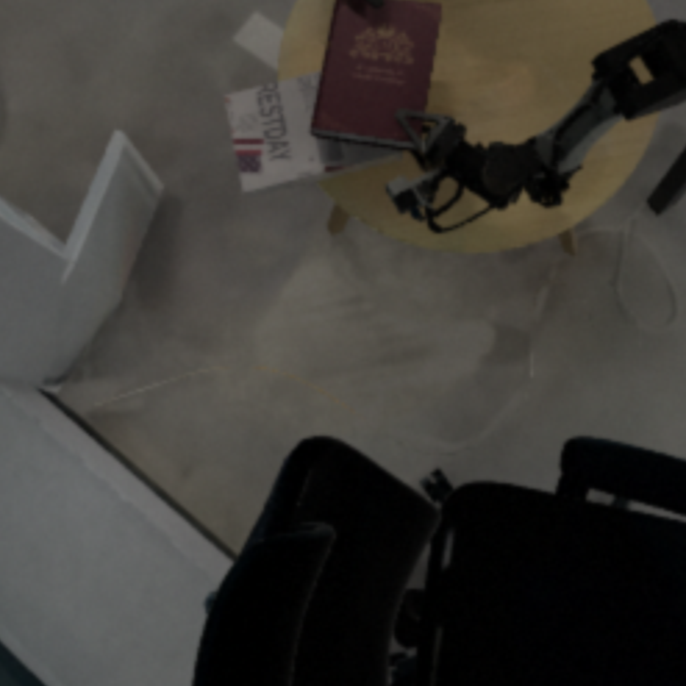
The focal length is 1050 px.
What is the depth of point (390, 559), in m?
1.496
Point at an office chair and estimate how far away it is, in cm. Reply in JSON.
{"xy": [634, 679], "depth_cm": 161.7}
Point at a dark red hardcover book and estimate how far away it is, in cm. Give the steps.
Location: (367, 65)
Edges: (322, 61), (430, 79)
Size in pixels = √((430 - 322)² + (79 - 61)²) = 109 px
Real size ≈ 16.2 cm
Distance from the camera = focal length · real size / size in pixels = 1050 · 16.2 / 109 = 156.1 cm
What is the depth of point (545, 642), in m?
1.642
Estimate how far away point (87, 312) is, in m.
2.239
